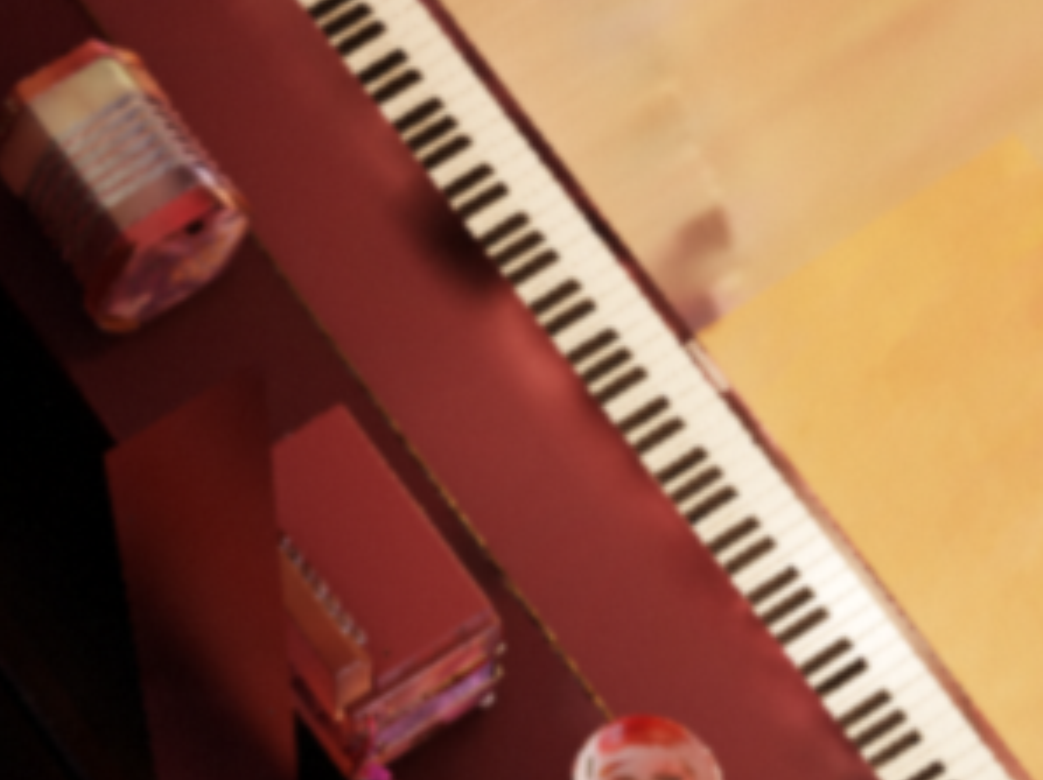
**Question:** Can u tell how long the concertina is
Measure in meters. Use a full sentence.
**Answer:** The real-world length of the concertina comes to approximately 0.25 meters.

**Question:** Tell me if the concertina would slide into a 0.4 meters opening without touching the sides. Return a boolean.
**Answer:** true

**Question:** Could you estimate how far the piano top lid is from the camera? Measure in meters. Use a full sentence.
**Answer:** Measured from the camera, the piano top lid is 4.53 meters away.

